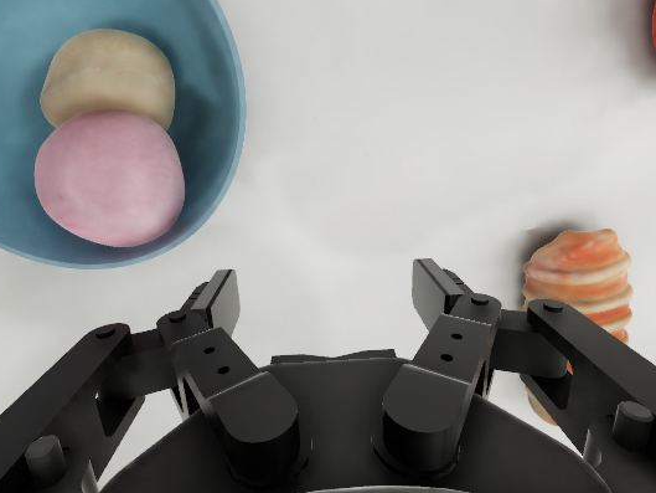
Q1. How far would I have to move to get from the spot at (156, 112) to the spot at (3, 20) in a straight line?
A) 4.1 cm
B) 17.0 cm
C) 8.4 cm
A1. C

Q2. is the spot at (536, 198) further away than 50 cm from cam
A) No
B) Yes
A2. A

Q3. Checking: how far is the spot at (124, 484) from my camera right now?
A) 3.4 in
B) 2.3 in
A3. B

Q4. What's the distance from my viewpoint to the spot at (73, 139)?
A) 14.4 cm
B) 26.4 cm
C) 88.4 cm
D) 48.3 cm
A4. A

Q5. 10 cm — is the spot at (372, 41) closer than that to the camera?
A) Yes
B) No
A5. B

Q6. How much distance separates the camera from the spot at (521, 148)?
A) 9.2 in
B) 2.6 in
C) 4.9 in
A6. A

